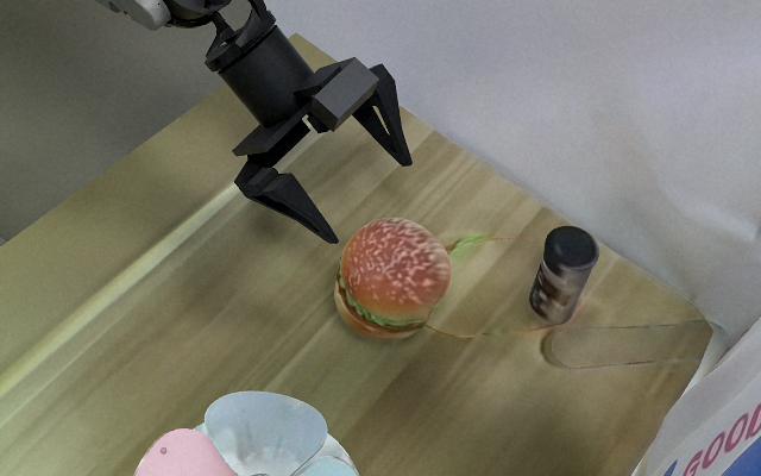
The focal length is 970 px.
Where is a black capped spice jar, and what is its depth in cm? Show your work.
Pixel: (554, 300)
Endpoints: (531, 289), (576, 305)
Size in pixels = √((576 - 531)² + (305 - 289)²) = 48 px
Real size ≈ 4.2 cm
Depth = focal length × real size / size in pixels = 970 × 4.2 / 48 = 84.9 cm
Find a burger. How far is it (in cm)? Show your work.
Pixel: (370, 275)
Endpoints: (362, 335), (418, 223)
Size in pixels = √((418 - 362)² + (335 - 223)²) = 125 px
Real size ≈ 10.9 cm
Depth = focal length × real size / size in pixels = 970 × 10.9 / 125 = 84.6 cm
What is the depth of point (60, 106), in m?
1.905
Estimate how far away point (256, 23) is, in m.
0.689
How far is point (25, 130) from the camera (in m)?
1.865
